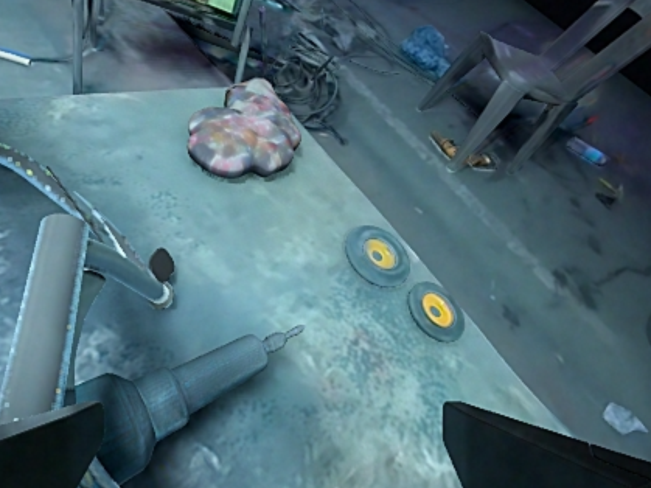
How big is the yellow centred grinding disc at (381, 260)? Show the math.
Real span ≈ 9.6 cm
Endpoints: (351, 230), (403, 282)
Span in pixels = sqrt((403 - 351)^2 + (282 - 230)^2) = 74 px
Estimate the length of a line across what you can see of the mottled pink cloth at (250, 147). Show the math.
Real span ≈ 10.9 cm
Endpoints: (221, 107), (270, 175)
Span in pixels = sqrt((270 - 221)^2 + (175 - 107)^2) = 84 px
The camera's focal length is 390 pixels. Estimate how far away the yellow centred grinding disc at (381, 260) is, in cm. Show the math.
Distance = focal length * real span / span in pixels = 390 * 9.6 / 74 = 50.6 cm
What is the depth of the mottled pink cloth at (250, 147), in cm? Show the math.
Distance = focal length * real span / span in pixels = 390 * 10.9 / 84 = 50.6 cm
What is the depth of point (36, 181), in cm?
34.9
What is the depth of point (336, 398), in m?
0.385
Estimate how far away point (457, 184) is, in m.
1.719
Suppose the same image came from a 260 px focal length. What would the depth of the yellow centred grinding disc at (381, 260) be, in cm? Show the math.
Distance = focal length * real span / span in pixels = 260 * 9.6 / 74 = 33.7 cm
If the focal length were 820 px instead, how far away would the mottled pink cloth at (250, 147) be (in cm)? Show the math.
Distance = focal length * real span / span in pixels = 820 * 10.9 / 84 = 106.4 cm
